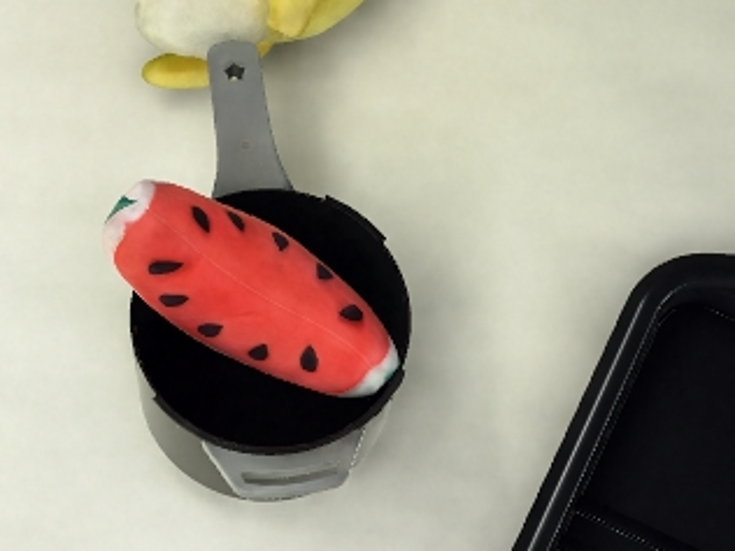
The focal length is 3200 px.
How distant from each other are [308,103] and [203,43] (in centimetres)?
6.9

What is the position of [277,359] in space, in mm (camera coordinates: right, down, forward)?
(-36, 33, 1276)

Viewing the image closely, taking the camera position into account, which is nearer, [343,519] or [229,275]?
[229,275]

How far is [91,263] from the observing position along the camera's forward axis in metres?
1.37

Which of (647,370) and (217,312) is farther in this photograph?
(647,370)

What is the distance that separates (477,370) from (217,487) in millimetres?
129

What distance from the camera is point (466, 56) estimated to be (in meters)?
1.40

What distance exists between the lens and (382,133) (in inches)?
54.76

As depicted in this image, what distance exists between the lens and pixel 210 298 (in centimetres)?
125.7

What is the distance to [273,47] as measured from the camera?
139.8cm

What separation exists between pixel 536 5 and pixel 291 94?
0.377 feet

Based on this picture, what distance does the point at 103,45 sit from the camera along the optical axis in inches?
54.89

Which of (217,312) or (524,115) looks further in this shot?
(524,115)

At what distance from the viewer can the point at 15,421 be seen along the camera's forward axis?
1352 mm

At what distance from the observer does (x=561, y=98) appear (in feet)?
4.59

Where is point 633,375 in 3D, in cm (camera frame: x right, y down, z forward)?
(11.3, 4.3, 136.7)

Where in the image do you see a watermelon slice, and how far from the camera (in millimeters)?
(247,315), 1262 millimeters

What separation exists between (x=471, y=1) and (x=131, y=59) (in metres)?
0.15
